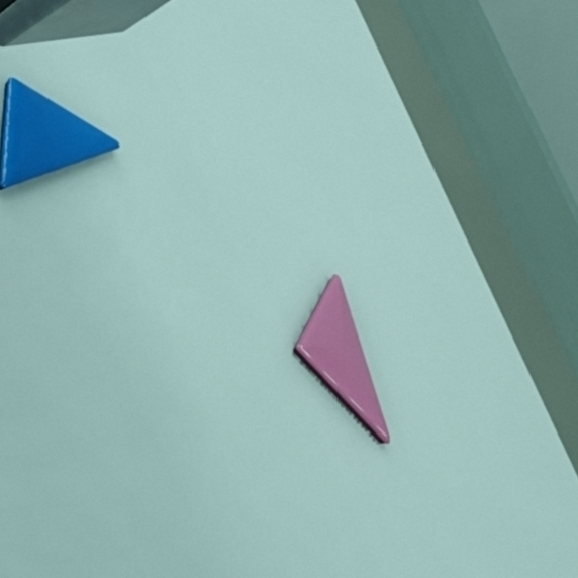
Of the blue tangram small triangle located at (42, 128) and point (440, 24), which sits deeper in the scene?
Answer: point (440, 24)
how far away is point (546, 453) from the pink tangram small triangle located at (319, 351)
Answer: 75 millimetres
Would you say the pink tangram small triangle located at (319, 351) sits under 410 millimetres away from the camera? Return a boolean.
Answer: false
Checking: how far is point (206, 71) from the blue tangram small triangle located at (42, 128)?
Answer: 67 millimetres
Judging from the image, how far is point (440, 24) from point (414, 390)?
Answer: 1576 millimetres
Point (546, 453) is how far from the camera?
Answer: 674 millimetres
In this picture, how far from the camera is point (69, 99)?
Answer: 610 millimetres
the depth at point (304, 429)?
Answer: 614 millimetres
